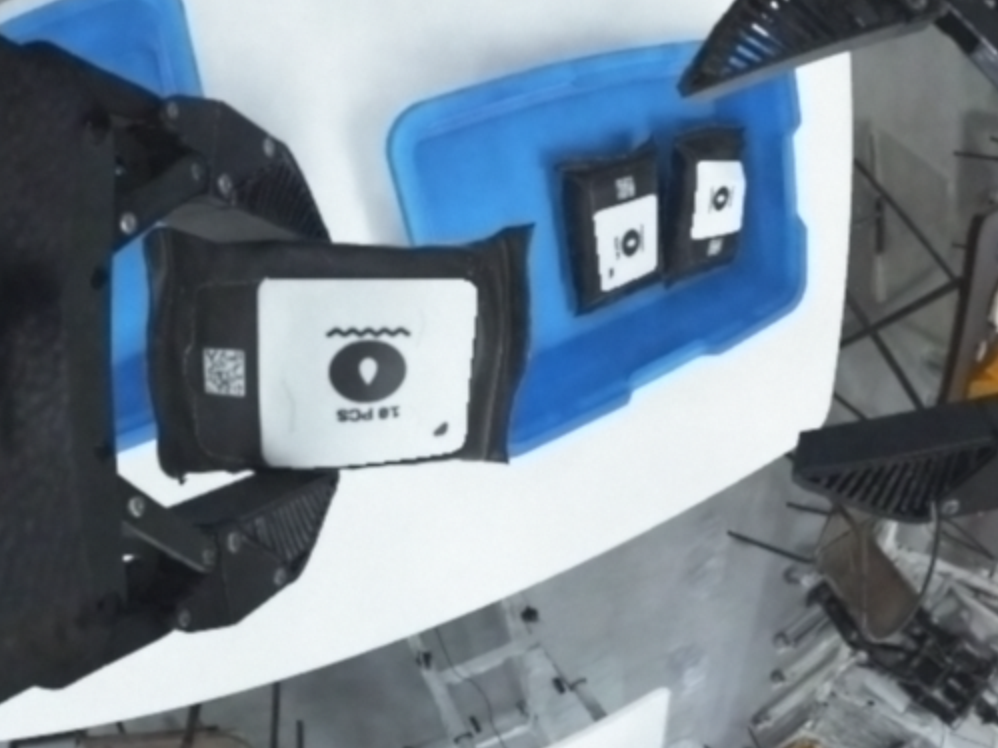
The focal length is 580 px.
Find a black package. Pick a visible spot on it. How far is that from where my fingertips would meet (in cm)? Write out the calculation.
Where the fingertips would meet: at (313, 361), depth ≈ 19.0 cm
Black package: at (415, 367), depth ≈ 16.7 cm
Ahead = object depth - fingertip depth = 16.7 - 19.0 = -2.3 cm
Right of the fingertips ≈ 4.1 cm
Down from the fingertips ≈ 0.0 cm
Total distance = √(ahead² + right² + down²) = √((-2.3)² + 4.1² + 0.0²) = 4.7 cm
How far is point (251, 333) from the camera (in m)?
0.153
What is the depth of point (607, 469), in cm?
54.3
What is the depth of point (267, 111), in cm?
31.4
